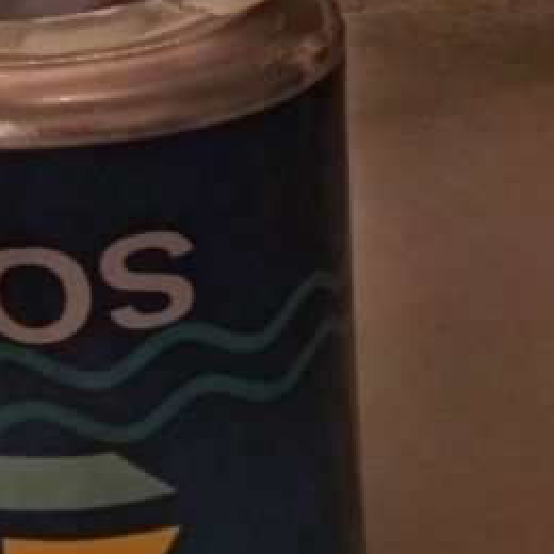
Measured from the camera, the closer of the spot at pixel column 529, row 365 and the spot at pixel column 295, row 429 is the spot at pixel column 295, row 429.
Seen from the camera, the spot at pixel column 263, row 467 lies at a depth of 17.8 centimetres.
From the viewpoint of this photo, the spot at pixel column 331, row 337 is 18.3 centimetres away.
